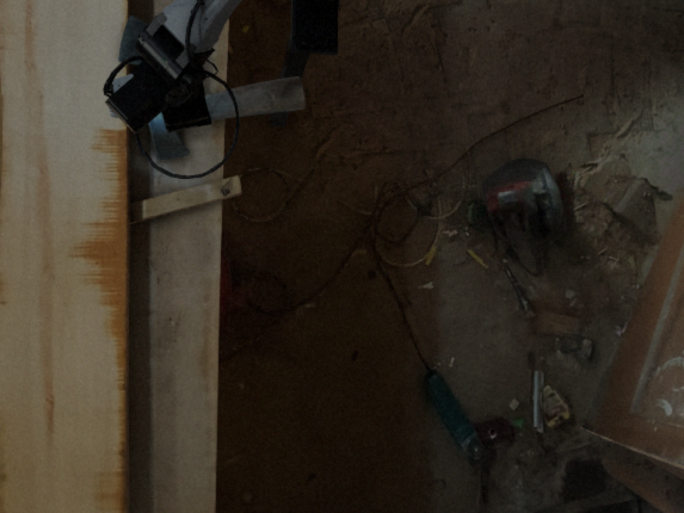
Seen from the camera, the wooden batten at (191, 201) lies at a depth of 46.3 inches.
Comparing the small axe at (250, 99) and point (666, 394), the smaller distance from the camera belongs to the small axe at (250, 99).
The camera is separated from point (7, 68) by 43.6 inches.
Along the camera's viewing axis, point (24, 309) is 43.2 inches out.
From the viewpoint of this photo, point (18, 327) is 43.1 inches away.
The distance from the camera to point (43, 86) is 43.9 inches.
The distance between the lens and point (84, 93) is 44.2 inches.
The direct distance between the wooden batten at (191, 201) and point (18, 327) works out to 12.9 inches.
